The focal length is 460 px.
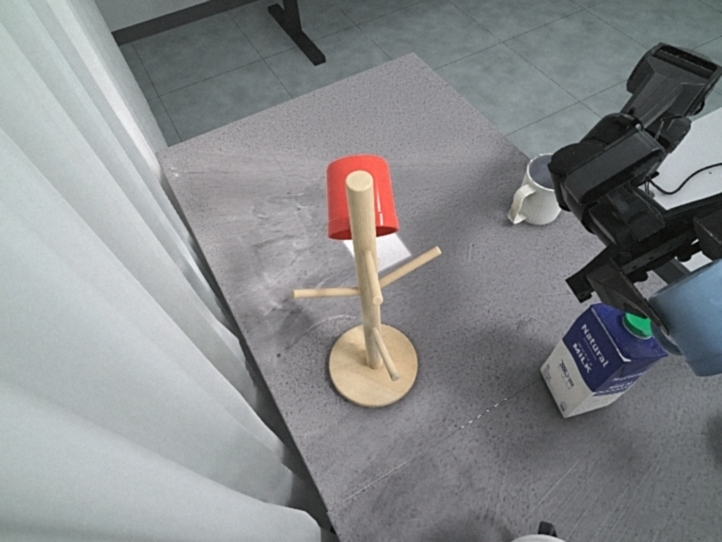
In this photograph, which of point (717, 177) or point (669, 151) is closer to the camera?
point (669, 151)

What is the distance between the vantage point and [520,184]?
86.0cm

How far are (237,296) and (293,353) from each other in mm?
144

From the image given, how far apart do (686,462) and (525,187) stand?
0.442 meters

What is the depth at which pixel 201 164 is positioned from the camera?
3.042ft

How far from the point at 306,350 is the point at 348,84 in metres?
0.647

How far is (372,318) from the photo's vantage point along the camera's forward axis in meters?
0.536

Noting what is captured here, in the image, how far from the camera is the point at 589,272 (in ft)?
1.366

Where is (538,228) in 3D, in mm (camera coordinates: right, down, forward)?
(313, -76, 805)

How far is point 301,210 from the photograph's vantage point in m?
0.851

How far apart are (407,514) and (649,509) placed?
0.989 feet

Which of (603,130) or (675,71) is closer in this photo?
(603,130)

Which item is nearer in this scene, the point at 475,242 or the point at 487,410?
the point at 487,410

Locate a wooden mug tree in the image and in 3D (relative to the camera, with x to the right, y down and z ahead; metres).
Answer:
[365, 362], at (0.006, 0.135, 0.672)

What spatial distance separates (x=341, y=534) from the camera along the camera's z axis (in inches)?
22.44

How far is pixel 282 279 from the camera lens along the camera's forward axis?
0.773 m

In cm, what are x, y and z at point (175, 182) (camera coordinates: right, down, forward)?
(-36.8, -17.6, 90.4)

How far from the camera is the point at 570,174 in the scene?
41.6 cm
